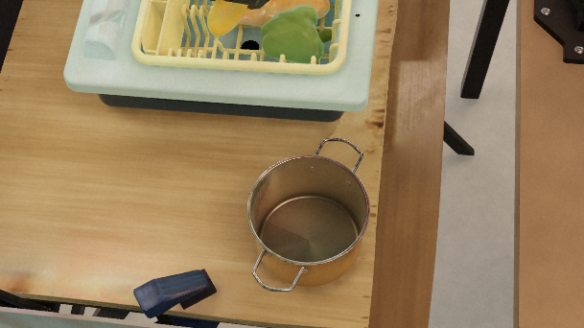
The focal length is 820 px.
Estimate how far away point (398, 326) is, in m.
0.682
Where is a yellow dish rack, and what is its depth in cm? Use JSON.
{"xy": [169, 16], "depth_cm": 72.6}
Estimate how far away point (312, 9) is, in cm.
71.1
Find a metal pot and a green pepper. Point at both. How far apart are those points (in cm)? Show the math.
Metal pot: at (326, 206), depth ~ 72.1 cm
Green pepper: at (288, 27), depth ~ 70.9 cm
Offset in the image plane ~ 15.9 cm
Depth offset = 72.1 - 70.9 = 1.2 cm
Distance = sqrt(offset in the image plane**2 + depth offset**2) = sqrt(15.9**2 + 1.2**2) = 15.9 cm
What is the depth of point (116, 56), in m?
0.712
